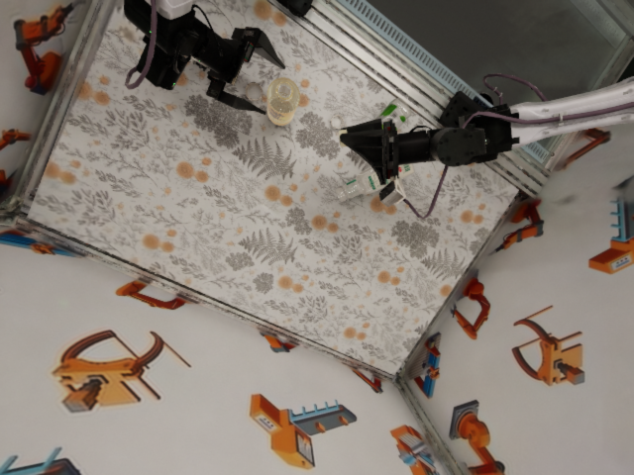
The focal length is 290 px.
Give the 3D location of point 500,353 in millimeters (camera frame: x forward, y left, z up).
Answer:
(751, -483, -306)

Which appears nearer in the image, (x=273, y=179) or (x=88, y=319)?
(x=88, y=319)

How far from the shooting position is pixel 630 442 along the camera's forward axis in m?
0.49

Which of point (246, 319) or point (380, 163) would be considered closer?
point (380, 163)

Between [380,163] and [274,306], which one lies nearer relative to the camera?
[380,163]

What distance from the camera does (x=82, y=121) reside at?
640 mm

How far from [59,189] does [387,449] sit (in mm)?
979

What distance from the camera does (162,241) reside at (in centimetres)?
72.9

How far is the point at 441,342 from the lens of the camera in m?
0.93

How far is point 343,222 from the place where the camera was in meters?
0.79

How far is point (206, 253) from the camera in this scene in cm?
75.4

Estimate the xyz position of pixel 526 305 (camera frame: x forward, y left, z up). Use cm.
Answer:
(75.2, -55.1, -17.9)

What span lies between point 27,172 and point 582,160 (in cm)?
145.1

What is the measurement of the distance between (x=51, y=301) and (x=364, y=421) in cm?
73.9

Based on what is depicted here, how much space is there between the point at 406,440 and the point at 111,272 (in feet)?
2.86

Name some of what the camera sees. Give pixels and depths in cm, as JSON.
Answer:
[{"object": "yellow bottle", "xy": [285, 108], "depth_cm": 53.8}]

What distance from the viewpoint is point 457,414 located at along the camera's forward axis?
30.60 inches

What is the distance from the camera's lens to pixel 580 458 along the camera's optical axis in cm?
53.5
